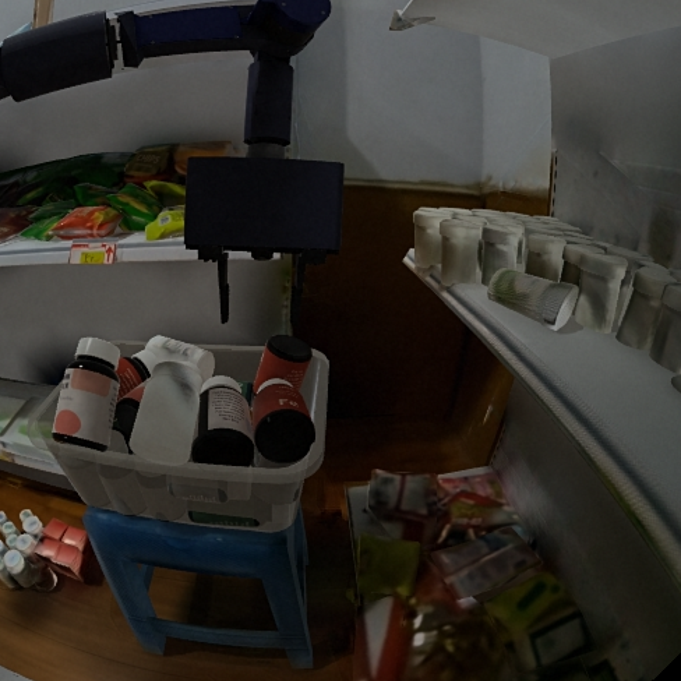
> Give me the depth of the blue plastic stool located at x=282, y=554.
37.9cm
> What depth does the camera see the surface at x=109, y=399 at?
30.4cm
> Which is at less depth: the jar located at x=515, y=286 or the yellow green snack pack located at x=540, y=603?
the jar
> Tell me whether the plastic bin located at x=271, y=498 is closer to the camera than the gold snack pack located at x=436, y=666.
yes
> Is the surface at x=424, y=645 more remote from the camera than the surface at x=101, y=179?
no
> Which is further into the scene, the surface at x=88, y=362 or the red label bottle located at x=279, y=350?
the red label bottle located at x=279, y=350
> Depth of the surface at x=479, y=614 from the viewer?
47.2cm
